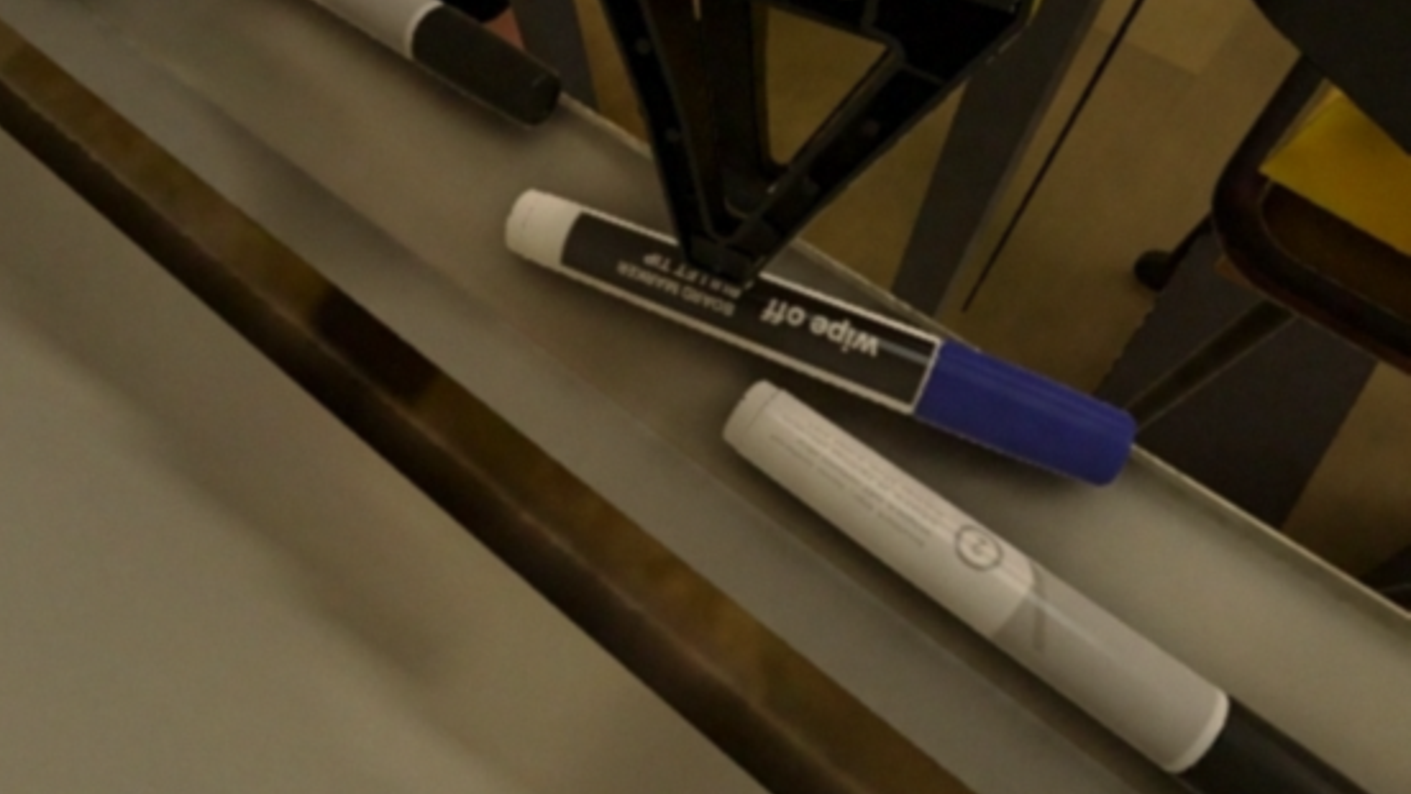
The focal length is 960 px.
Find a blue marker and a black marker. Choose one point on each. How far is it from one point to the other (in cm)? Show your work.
Blue marker: pixel (708, 303), depth ≈ 21.0 cm
Black marker: pixel (792, 436), depth ≈ 19.5 cm
Difference in the image plane ≈ 3.1 cm
Depth difference = 21.0 - 19.5 = 1.5 cm
Straight-line distance = √(difference in the image plane² + depth difference²) = √(3.1² + 1.5²) = 3.4 cm
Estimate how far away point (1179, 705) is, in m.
0.167
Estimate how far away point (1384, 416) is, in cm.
94.8
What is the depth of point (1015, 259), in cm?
106.4
